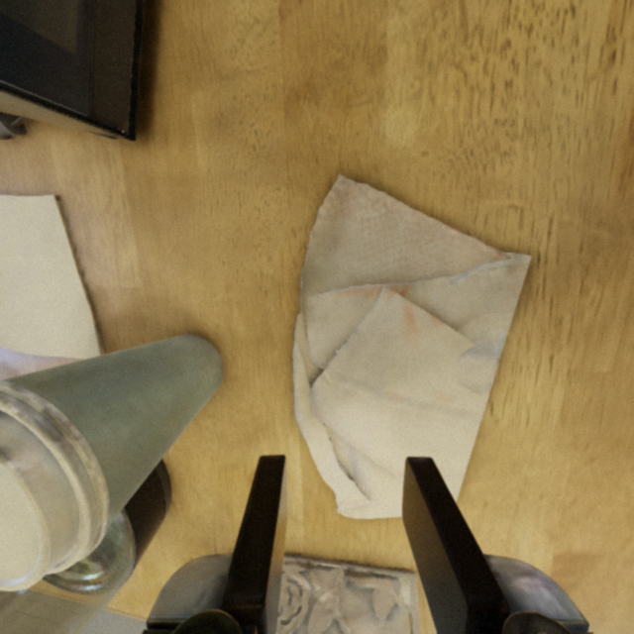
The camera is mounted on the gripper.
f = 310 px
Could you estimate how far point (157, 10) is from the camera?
Approx. 20.5 cm

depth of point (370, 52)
Approx. 18.4 cm

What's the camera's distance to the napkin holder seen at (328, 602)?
Approx. 24.3 cm

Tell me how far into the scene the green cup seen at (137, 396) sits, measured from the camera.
Approx. 16.2 cm

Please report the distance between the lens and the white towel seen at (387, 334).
Approx. 20.7 cm

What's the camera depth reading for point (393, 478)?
Approx. 24.0 cm

